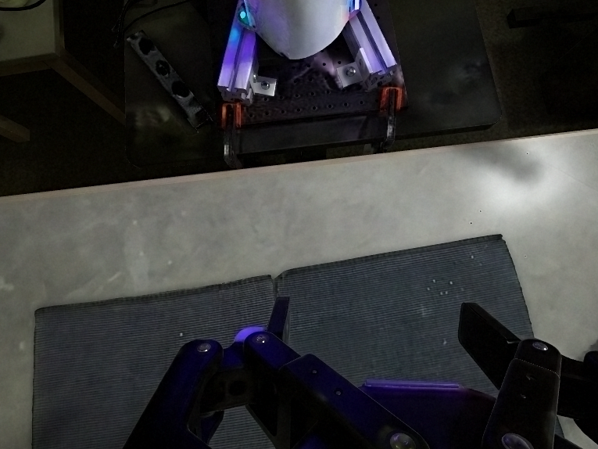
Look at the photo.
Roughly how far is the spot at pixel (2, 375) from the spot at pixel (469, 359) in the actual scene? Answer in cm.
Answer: It comes to 62.1 cm.
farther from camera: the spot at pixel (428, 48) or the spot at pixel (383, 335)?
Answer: I'd go with the spot at pixel (428, 48).
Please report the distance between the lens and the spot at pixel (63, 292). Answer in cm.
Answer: Roughly 44.0 cm from the viewpoint.
